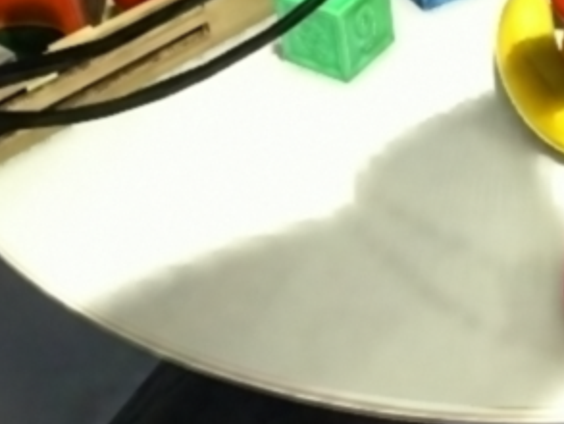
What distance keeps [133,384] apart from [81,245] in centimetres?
131.0

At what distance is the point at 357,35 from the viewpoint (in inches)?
27.26

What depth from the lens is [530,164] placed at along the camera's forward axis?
2.045 ft

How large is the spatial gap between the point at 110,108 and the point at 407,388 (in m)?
0.247

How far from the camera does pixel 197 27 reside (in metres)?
0.766

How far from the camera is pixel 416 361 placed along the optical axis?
53.9 centimetres

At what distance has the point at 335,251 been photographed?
60.0 cm

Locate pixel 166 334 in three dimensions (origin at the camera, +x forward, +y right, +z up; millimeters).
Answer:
(578, -58, -62)

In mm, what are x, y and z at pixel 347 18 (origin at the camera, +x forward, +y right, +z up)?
(677, 40, 120)

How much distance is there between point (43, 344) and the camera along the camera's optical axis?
5.509 ft

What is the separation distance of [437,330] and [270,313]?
8.8 centimetres

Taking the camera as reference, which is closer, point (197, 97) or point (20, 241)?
point (20, 241)

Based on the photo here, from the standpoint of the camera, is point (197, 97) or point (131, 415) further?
point (131, 415)

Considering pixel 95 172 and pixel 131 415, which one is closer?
pixel 95 172

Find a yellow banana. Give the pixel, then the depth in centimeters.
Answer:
(551,120), 60.8 centimeters

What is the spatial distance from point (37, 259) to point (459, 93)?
270 millimetres

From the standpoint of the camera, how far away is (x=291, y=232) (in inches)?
24.24

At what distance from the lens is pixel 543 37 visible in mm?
649
